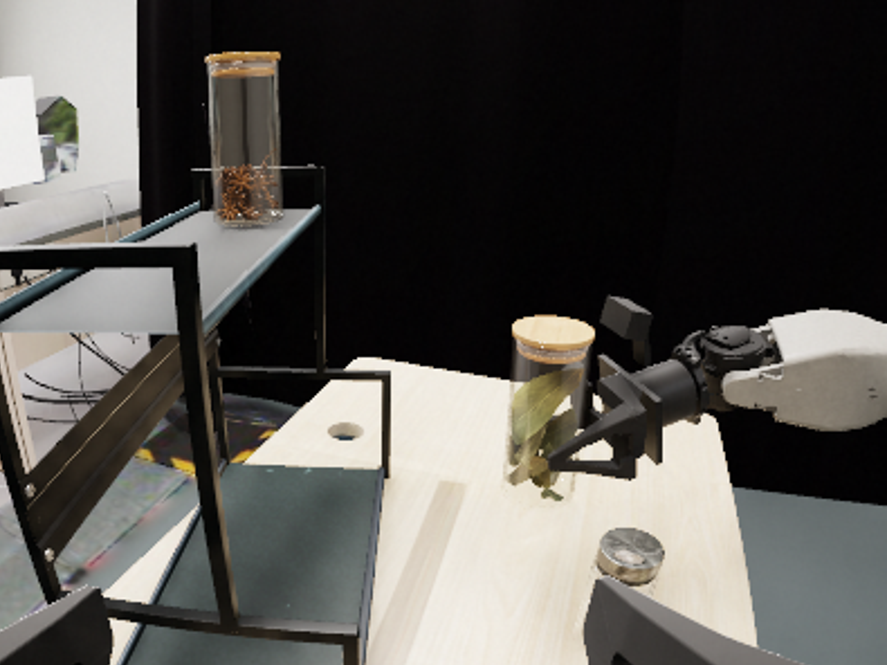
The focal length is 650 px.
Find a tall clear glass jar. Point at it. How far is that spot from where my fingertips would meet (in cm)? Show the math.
Where the fingertips would meet: pixel (345, 620), depth ≈ 10.9 cm
Tall clear glass jar: pixel (546, 392), depth ≈ 50.0 cm
Ahead = object depth − fingertip depth = 50.0 − 10.9 = 39.1 cm
Right of the fingertips ≈ 14.0 cm
Down from the fingertips ≈ -0.8 cm
Total distance = √(ahead² + right² + down²) = √(39.1² + 14.0² + (-0.8)²) = 41.5 cm
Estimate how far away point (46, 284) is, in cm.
36.9
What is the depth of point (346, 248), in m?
1.84
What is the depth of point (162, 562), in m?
0.60
